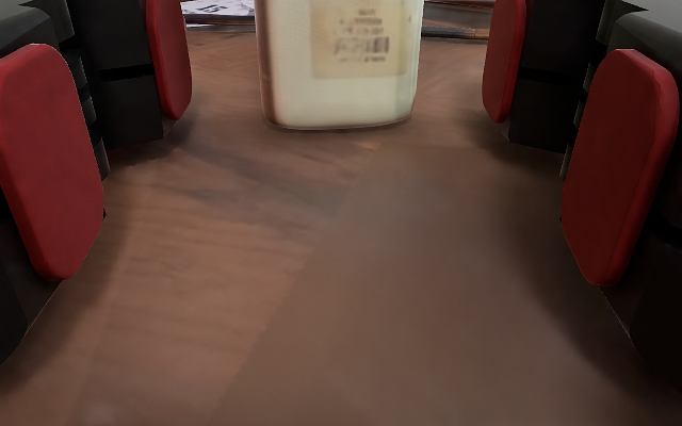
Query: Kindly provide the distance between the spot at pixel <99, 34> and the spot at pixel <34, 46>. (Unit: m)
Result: Close to 0.047 metres.
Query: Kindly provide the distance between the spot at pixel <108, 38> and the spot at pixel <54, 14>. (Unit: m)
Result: Close to 0.020 metres.
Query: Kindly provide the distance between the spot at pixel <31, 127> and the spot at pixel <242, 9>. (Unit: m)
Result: Close to 0.254 metres.
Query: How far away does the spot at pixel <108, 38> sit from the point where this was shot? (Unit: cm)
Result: I'd say 11.8 centimetres.
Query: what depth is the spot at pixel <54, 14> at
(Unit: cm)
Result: 9.8 centimetres, roughly.
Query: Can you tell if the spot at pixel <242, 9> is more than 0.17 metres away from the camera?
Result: Yes.
